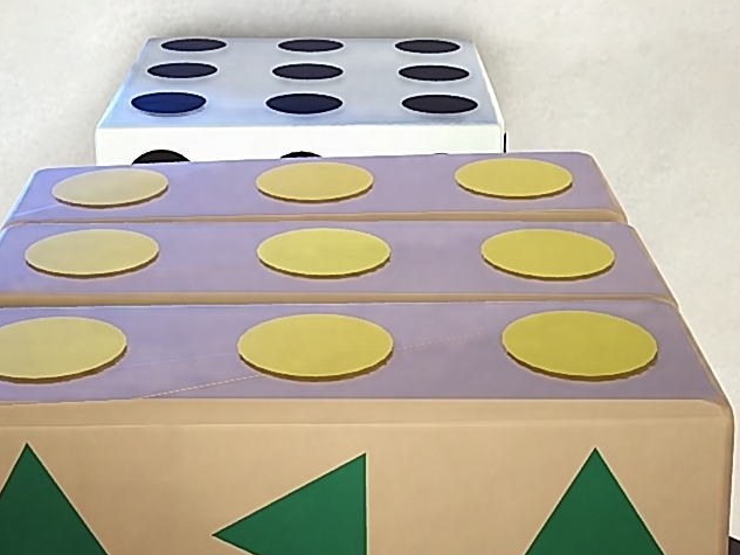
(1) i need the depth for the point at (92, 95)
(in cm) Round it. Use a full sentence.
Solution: The point at (92, 95) sits 27 centimeters from the camera.
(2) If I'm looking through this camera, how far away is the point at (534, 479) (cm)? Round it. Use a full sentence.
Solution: The estimated depth of the point at (534, 479) from the camera is 10 centimeters.
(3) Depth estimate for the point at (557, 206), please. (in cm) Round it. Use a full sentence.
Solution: The depth of the point at (557, 206) is 14 centimeters.
